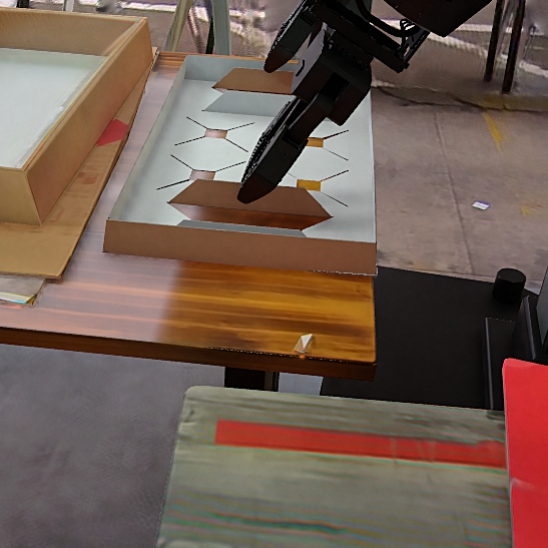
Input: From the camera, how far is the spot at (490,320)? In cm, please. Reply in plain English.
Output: As far as I can tell, the spot at (490,320) is 143.8 centimeters from the camera.
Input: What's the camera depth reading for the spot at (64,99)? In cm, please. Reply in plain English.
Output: Measured from the camera, the spot at (64,99) is 103.3 centimeters away.
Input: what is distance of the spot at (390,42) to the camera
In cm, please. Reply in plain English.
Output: The depth of the spot at (390,42) is 75.5 centimeters.
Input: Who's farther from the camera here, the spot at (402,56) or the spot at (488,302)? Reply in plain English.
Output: Of the spot at (402,56) and the spot at (488,302), the one sitting further away is the spot at (488,302).
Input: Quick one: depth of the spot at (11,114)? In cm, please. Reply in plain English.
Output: From the lens, the spot at (11,114) is about 98.5 centimeters away.
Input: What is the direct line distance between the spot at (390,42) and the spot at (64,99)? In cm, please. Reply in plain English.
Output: The vector from the spot at (390,42) to the spot at (64,99) has a length of 46.0 centimeters.
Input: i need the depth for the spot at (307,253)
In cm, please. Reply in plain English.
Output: From the lens, the spot at (307,253) is about 73.9 centimeters away.
